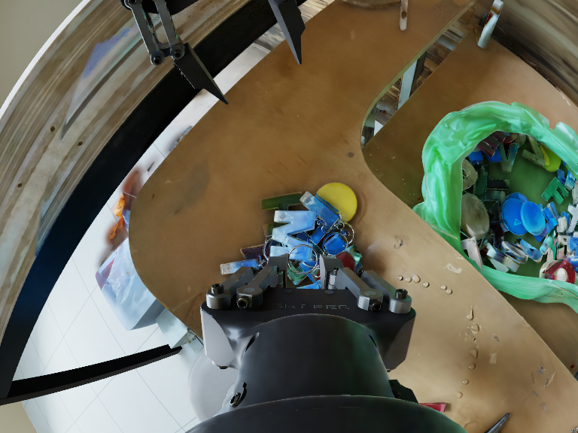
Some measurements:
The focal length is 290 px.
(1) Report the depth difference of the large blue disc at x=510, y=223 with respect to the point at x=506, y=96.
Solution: -5.3 cm
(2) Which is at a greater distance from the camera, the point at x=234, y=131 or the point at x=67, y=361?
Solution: The point at x=67, y=361
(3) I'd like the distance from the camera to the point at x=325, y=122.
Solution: 32.0 cm
